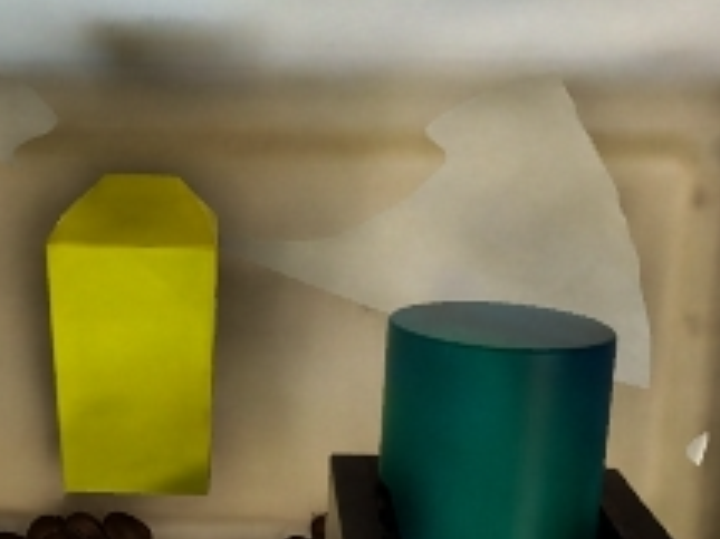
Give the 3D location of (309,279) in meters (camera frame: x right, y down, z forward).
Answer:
(-0.010, 0.002, 0.222)

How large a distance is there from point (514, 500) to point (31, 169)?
0.118 meters

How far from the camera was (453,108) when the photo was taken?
0.732ft

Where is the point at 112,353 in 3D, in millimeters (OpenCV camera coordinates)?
(-45, 15, 201)

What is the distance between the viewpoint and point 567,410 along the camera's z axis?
0.143 metres

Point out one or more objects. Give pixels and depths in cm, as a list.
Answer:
- long yellow block (122, 366): 20.3 cm

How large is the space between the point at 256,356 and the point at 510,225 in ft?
0.181

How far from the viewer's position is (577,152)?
218 millimetres

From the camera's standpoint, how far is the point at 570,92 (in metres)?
0.226

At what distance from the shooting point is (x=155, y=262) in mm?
191

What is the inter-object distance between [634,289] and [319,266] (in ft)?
0.188

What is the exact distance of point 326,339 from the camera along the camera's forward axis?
0.746 ft

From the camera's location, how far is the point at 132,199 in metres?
0.202

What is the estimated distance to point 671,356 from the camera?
23.8 centimetres
